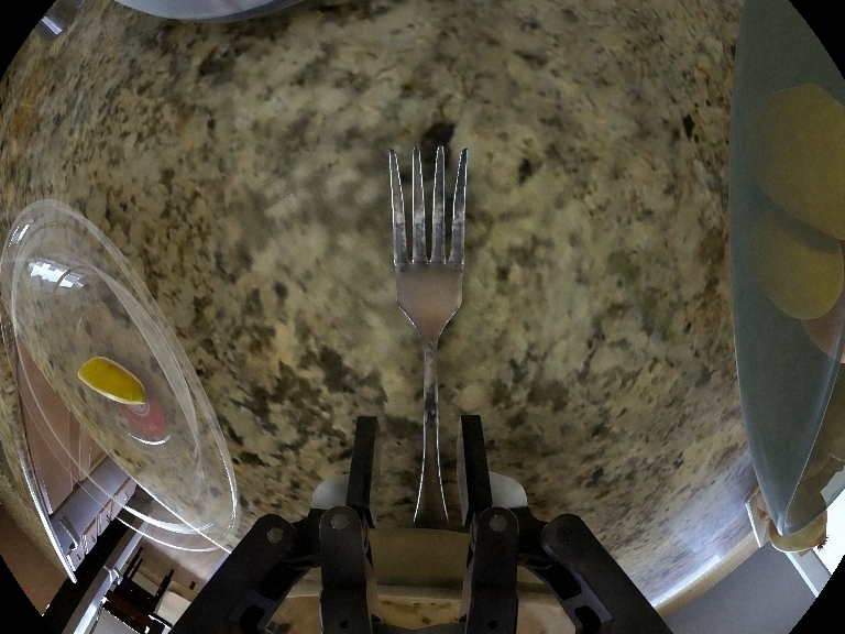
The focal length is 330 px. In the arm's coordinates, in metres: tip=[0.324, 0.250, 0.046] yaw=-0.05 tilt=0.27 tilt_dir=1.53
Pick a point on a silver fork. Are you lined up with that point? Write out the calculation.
Silver fork: at (423, 281)
Spot straight below the gripper: (420, 397)
Error right in the picture ≈ 0.001 m
Error up in the picture ≈ 0.053 m
Picture right, in the arm's axes = (cos(yaw), sin(yaw)) = (cos(-0.05), sin(-0.05)) = (0.999, -0.050)
Picture up, in the arm's axes = (-sin(yaw), cos(yaw)) = (0.050, 0.999)
Move = error right × picture right + error up × picture up = 0.001 × (0.999, -0.050) + 0.053 × (0.050, 0.999) = (0.004, 0.053) m
Goal = tip + move = (0.324, 0.250) + (0.004, 0.053) = (0.328, 0.303) m
Distance to move = √(0.004² + 0.053²) = 0.053 m
Lined up (within 0.02 m)? 0.053 ≥ 0.02, so no
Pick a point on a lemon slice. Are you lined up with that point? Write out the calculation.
Lemon slice: at (108, 370)
Spot straight below the gripper: (420, 397)
Error right in the picture ≈ -0.182 m
Error up in the picture ≈ 0.010 m
Picture right, in the arm's axes = (cos(yaw), sin(yaw)) = (cos(-0.05), sin(-0.05)) = (0.999, -0.050)
Picture up, in the arm's axes = (-sin(yaw), cos(yaw)) = (0.050, 0.999)
Move = error right × picture right + error up × picture up = -0.182 × (0.999, -0.050) + 0.010 × (0.050, 0.999) = (-0.181, 0.019) m
Goal = tip + move = (0.324, 0.250) + (-0.181, 0.019) = (0.143, 0.269) m
Distance to move = √((-0.181)² + 0.019²) = 0.182 m
Lined up (within 0.02 m)? 0.182 ≥ 0.02, so no
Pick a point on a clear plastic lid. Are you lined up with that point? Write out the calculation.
Clear plastic lid: at (97, 288)
Spot straight below the gripper: (420, 397)
Error right in the picture ≈ -0.187 m
Error up in the picture ≈ 0.056 m
Picture right, in the arm's axes = (cos(yaw), sin(yaw)) = (cos(-0.05), sin(-0.05)) = (0.999, -0.050)
Picture up, in the arm's axes = (-sin(yaw), cos(yaw)) = (0.050, 0.999)
Move = error right × picture right + error up × picture up = -0.187 × (0.999, -0.050) + 0.056 × (0.050, 0.999) = (-0.184, 0.065) m
Goal = tip + move = (0.324, 0.250) + (-0.184, 0.065) = (0.140, 0.315) m
Distance to move = √((-0.184)² + 0.065²) = 0.195 m
Lined up (within 0.02 m)? 0.195 ≥ 0.02, so no
